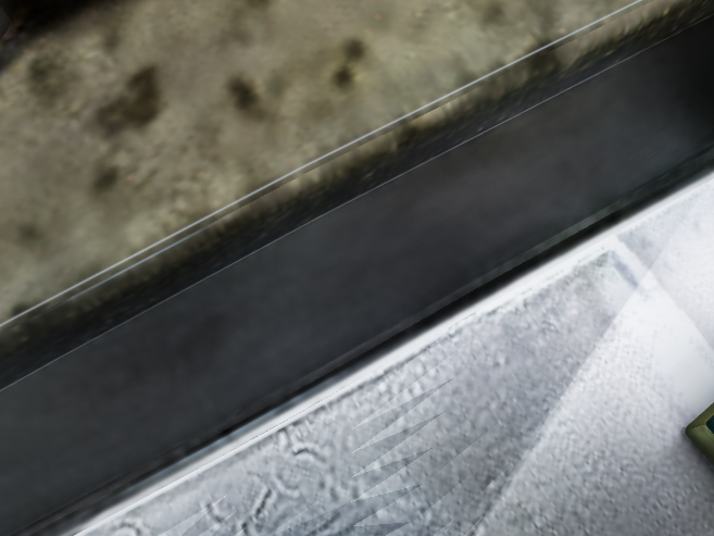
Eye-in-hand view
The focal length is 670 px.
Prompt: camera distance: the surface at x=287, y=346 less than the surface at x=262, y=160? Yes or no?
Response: No

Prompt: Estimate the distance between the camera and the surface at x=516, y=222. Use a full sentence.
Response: In camera coordinates, the surface at x=516, y=222 has a depth of 23.7 cm.

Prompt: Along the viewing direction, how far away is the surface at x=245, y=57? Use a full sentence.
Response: The estimated depth of the surface at x=245, y=57 from the camera is 13.9 cm.

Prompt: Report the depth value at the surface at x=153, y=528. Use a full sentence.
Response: The distance between the camera and the surface at x=153, y=528 comes out to 24.8 cm.

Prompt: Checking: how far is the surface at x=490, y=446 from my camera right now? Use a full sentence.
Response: In camera coordinates, the surface at x=490, y=446 has a depth of 26.1 cm.

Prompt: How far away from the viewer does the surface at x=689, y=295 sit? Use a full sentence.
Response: Along the camera's viewing axis, the surface at x=689, y=295 is 28.2 cm out.

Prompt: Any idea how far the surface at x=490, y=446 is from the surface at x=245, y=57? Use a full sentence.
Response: Taking depth into account, the surface at x=490, y=446 and the surface at x=245, y=57 are 18.3 cm apart.

